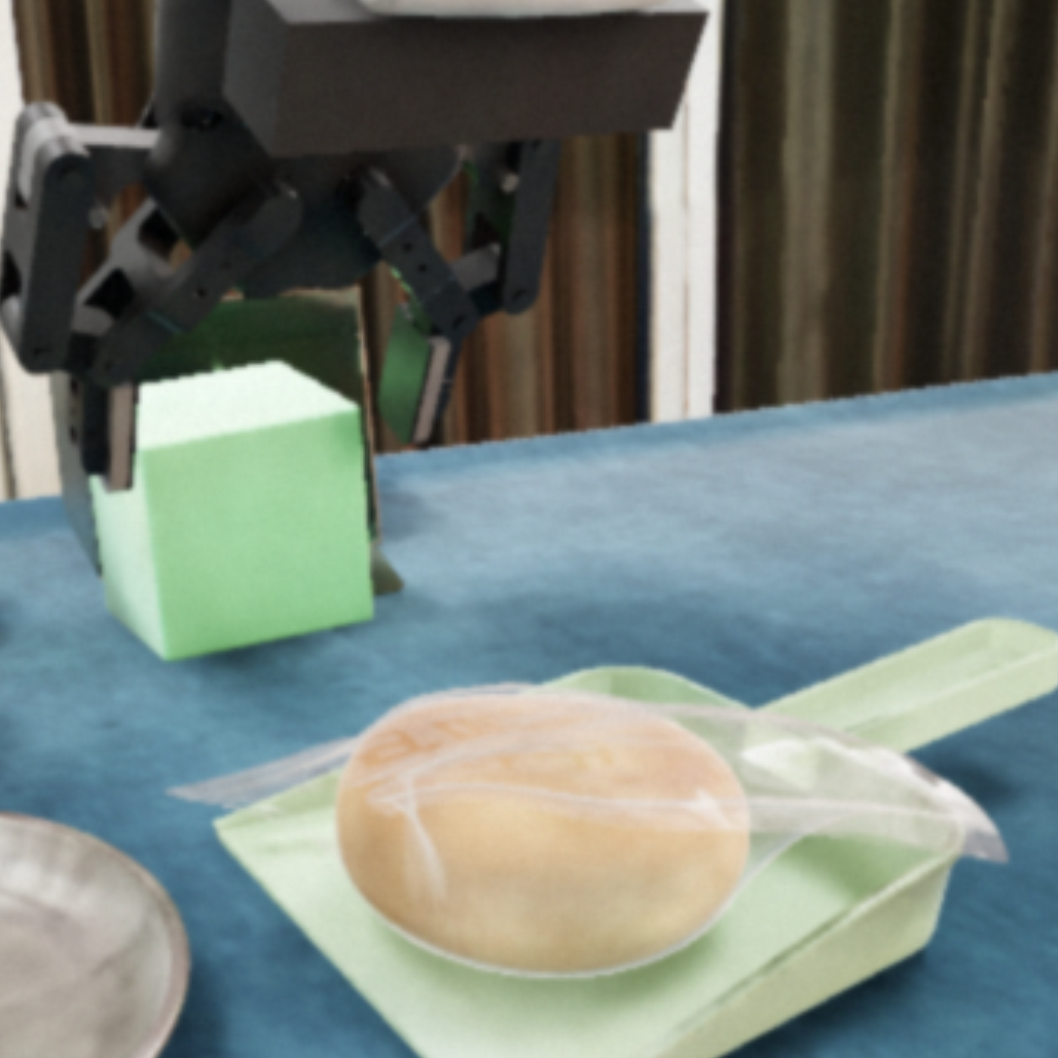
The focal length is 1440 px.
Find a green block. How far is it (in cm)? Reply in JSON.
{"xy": [211, 498], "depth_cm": 42.4}
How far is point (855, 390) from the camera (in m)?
0.948
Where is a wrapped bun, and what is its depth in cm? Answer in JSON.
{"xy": [612, 791], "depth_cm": 22.0}
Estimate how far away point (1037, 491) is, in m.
0.585
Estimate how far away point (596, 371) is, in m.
0.993
